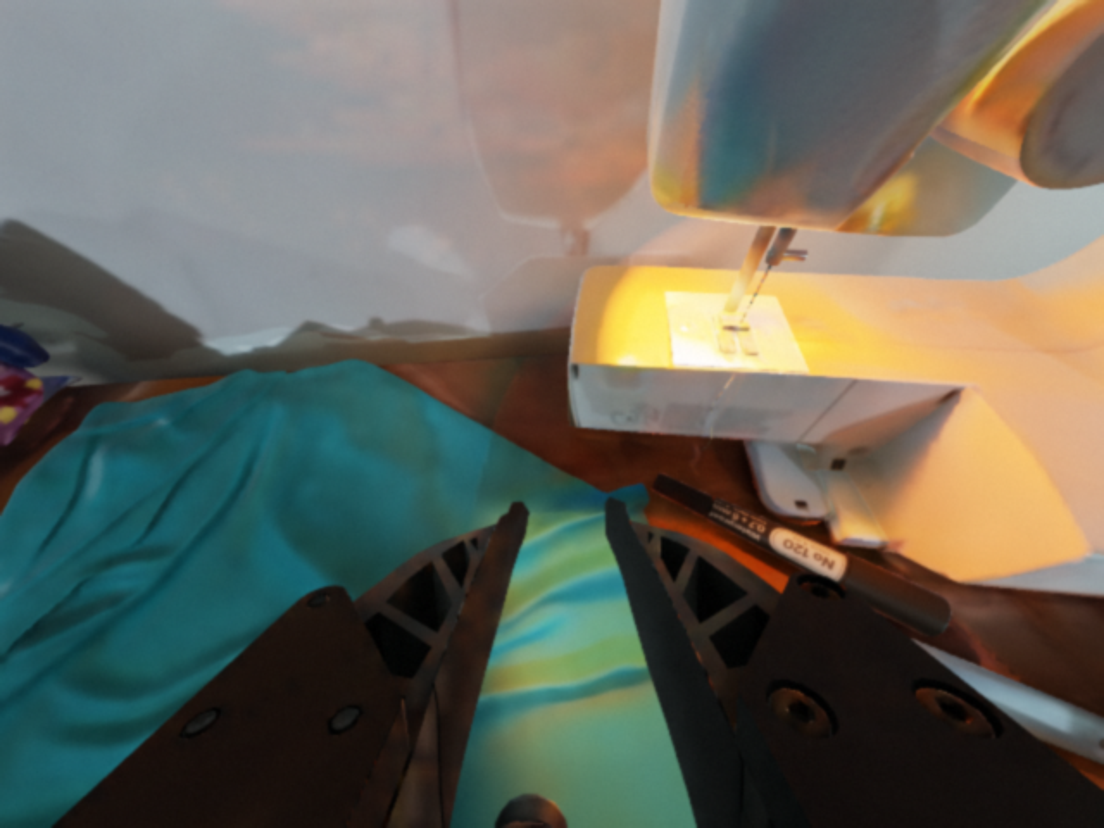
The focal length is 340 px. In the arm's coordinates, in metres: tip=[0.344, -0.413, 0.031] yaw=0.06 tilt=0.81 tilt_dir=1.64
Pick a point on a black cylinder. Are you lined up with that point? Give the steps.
Black cylinder: at (697, 502)
Going straight down, the gripper lands at: (559, 567)
Offset right in the picture: about 0.083 m
Offset up in the picture: about 0.031 m
Picture right, in the arm's axes = (cos(yaw), sin(yaw)) = (cos(0.06), sin(0.06)) = (0.998, 0.060)
Picture up, in the arm's axes = (-sin(yaw), cos(yaw)) = (-0.060, 0.998)
Move = offset right * picture right + offset up * picture up = 0.083 * (0.998, 0.060) + 0.031 * (-0.060, 0.998) = (0.081, 0.036) m
Goal = tip + move = (0.344, -0.413) + (0.081, 0.036) = (0.425, -0.377) m
Length of the move = sqrt(0.081^2 + 0.036^2) = 0.089 m
Lined up (within 0.02 m)? 0.089 >= 0.02, so no
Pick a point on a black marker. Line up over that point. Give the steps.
Black marker: at (903, 602)
Going straight down, the gripper lands at: (559, 567)
Offset right in the picture: about 0.162 m
Offset up in the picture: about -0.023 m
Picture right, in the arm's axes = (cos(yaw), sin(yaw)) = (cos(0.06), sin(0.06)) = (0.998, 0.060)
Picture up, in the arm's axes = (-sin(yaw), cos(yaw)) = (-0.060, 0.998)
Move = offset right * picture right + offset up * picture up = 0.162 * (0.998, 0.060) + (-0.023) * (-0.060, 0.998) = (0.163, -0.013) m
Goal = tip + move = (0.344, -0.413) + (0.163, -0.013) = (0.507, -0.426) m
Length of the move = sqrt(0.163^2 + (-0.013)^2) = 0.164 m
Lined up to begin with (within 0.02 m)? 0.164 >= 0.02, so no
